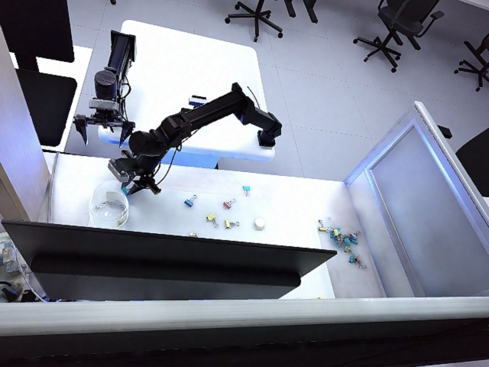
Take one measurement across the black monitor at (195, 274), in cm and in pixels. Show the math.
Actual size ≈ 51.9 cm
Edge pixels: (23, 258), (300, 284)
Size in the image = sqrt((300 - 23)^2 + (284 - 258)^2) = 278 px
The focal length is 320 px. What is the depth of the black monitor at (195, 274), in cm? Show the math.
Depth = focal length * actual size / size in the image = 320 * 51.9 / 278 = 59.7 cm
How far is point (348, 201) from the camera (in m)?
1.33
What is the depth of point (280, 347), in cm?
76.7
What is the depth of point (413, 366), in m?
1.80
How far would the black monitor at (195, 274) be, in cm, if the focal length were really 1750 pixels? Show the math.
Depth = focal length * actual size / size in the image = 1750 * 51.9 / 278 = 326.7 cm
